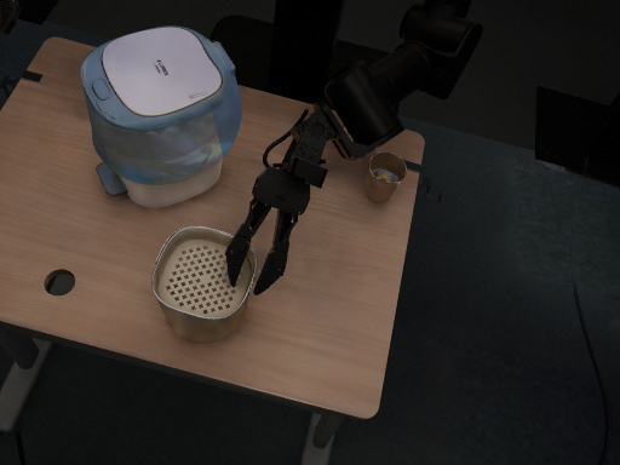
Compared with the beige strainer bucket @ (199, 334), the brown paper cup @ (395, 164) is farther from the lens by 0.19 metres.
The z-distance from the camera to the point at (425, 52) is 1.09 metres.
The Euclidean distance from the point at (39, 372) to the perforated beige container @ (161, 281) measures 0.84 metres.
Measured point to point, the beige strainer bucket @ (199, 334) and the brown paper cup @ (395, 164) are 0.47 metres apart.
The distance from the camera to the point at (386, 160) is 1.19 metres.
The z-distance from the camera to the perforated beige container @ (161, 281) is 0.97 metres.
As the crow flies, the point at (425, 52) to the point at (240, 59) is 0.86 metres.
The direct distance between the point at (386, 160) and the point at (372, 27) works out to 1.40 metres.
